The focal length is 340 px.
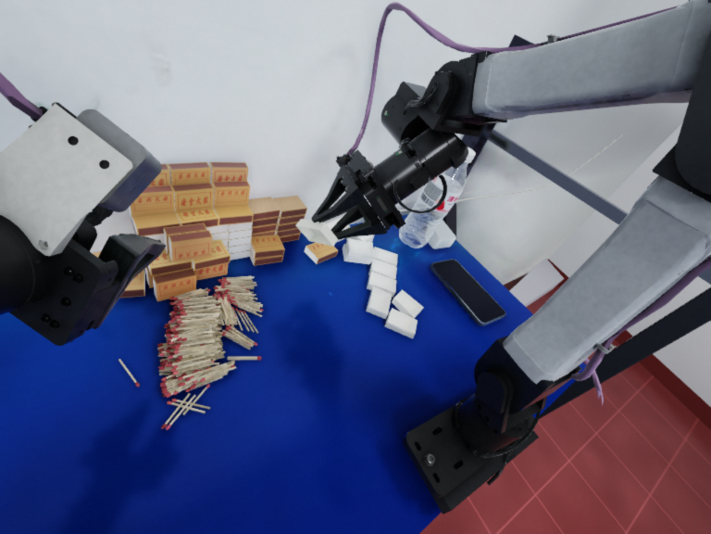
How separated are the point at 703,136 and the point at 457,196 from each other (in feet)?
1.475

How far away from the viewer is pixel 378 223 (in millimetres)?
445

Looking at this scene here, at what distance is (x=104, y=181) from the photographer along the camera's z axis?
18.4 cm

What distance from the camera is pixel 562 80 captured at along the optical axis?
0.283 metres

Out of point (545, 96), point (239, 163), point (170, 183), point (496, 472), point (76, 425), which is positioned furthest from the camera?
point (239, 163)

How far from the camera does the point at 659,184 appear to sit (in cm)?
23.0

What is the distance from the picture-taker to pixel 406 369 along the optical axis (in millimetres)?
509

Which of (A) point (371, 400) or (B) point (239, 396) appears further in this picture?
(A) point (371, 400)

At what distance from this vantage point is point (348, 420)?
42.6cm

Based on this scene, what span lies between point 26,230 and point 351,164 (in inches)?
12.41

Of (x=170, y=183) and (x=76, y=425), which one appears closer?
(x=76, y=425)

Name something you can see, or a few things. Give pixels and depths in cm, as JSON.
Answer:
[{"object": "black phone", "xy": [465, 286], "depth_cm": 68.0}, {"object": "white matchbox tray", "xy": [313, 230], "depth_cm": 48.3}]

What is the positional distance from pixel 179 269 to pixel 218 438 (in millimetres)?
221

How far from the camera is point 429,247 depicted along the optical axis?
0.754 meters

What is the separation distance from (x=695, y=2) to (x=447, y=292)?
0.506 m

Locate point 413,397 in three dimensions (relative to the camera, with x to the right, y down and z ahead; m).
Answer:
(0.082, 0.184, 0.479)

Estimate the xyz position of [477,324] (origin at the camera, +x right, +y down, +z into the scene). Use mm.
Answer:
(226, 107, 629)

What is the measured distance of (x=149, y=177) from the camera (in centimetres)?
20.6
